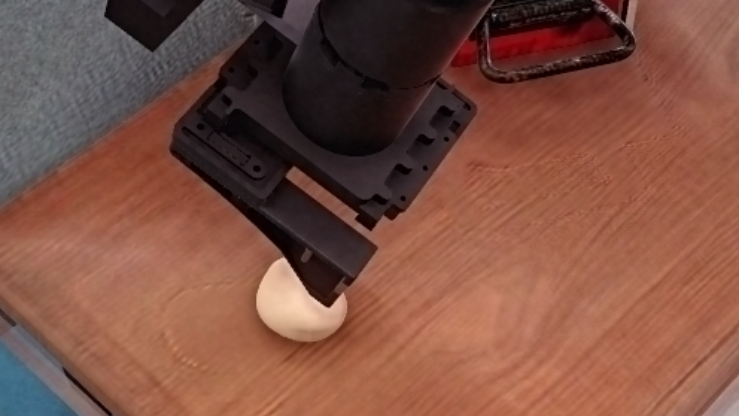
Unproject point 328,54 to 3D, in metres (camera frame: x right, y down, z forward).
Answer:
(-0.016, -0.059, 0.461)

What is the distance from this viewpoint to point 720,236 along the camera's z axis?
0.680 meters

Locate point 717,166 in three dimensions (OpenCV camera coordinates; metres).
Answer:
(0.209, -0.025, 0.717)

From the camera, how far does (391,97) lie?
463 millimetres

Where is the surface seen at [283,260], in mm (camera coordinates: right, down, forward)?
(-47, 29, 640)

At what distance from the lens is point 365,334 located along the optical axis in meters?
0.644

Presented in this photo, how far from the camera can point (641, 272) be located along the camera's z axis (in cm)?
66.5

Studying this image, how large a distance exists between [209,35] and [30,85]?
0.144 metres

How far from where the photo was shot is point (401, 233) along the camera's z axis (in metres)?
0.693

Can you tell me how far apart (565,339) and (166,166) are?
27.5 cm

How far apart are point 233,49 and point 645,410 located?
381 mm

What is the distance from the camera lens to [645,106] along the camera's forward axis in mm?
755

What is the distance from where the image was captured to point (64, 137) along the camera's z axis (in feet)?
2.476

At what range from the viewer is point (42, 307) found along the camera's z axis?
2.192 feet

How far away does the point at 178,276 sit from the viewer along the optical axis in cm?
67.9
